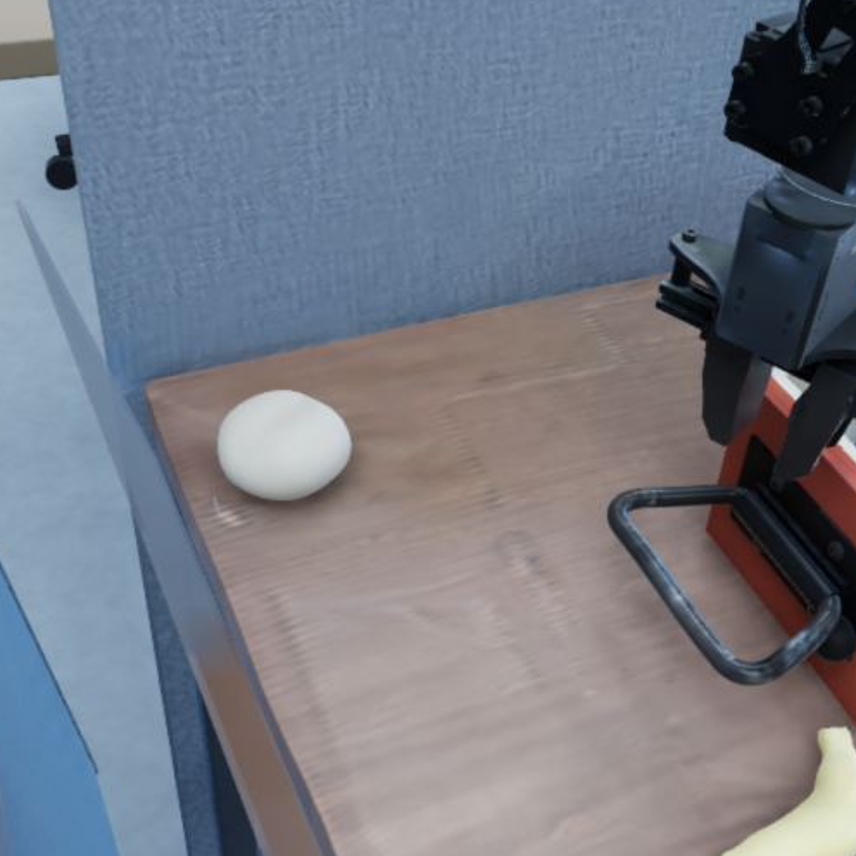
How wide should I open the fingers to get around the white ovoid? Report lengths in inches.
Something like 2.2 inches.
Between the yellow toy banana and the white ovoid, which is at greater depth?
I think the white ovoid.
